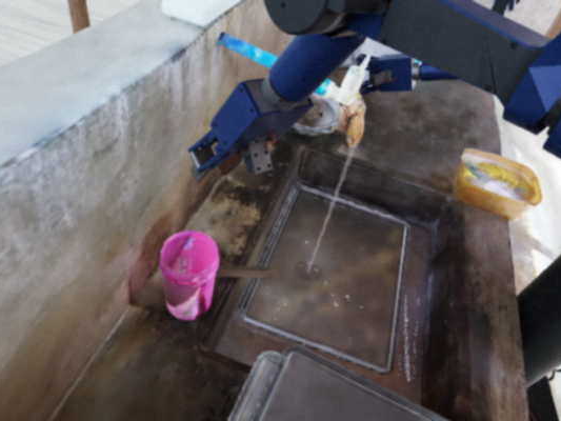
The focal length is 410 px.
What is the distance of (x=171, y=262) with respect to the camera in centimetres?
68.2

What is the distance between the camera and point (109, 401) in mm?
594

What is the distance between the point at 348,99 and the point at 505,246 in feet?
1.977

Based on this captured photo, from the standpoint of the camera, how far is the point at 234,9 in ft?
2.294

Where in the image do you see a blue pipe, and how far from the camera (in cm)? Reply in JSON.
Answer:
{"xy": [265, 60], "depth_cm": 65.5}

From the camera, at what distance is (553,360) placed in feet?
2.845

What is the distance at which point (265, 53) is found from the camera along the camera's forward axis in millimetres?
656

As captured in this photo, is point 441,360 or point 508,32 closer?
point 508,32

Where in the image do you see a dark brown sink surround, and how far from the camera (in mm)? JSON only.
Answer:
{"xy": [449, 317], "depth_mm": 814}

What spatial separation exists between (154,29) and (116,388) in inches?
20.97

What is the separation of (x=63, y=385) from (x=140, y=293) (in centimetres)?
19.0

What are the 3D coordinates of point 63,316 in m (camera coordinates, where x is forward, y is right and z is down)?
(0.508, -0.271, 0.132)

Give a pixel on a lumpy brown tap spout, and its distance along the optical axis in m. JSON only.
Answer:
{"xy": [354, 112], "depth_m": 0.644}

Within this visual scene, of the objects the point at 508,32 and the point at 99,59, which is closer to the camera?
the point at 508,32

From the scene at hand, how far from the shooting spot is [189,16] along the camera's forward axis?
24.04 inches

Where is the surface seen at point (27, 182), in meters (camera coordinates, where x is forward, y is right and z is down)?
(0.370, -0.230, -0.025)

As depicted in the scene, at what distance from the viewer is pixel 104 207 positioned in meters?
0.514

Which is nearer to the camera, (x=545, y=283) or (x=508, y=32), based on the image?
(x=508, y=32)

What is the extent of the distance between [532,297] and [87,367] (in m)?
0.859

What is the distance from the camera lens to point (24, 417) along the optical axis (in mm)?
499

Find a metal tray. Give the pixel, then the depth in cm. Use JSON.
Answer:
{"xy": [372, 259], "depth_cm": 101.7}

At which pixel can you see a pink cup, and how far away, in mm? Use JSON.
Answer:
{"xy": [185, 251], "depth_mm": 687}
